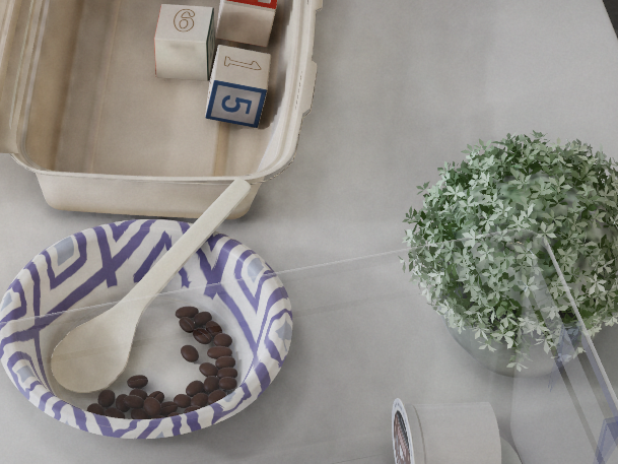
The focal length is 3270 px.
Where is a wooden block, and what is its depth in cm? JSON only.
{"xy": [250, 75], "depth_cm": 178.9}
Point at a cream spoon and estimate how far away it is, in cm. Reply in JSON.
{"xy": [189, 248], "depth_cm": 168.8}
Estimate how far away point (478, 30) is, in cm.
186.0
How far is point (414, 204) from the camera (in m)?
1.76
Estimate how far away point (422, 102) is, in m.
1.82
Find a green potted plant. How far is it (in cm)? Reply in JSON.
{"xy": [572, 215], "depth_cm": 159.4}
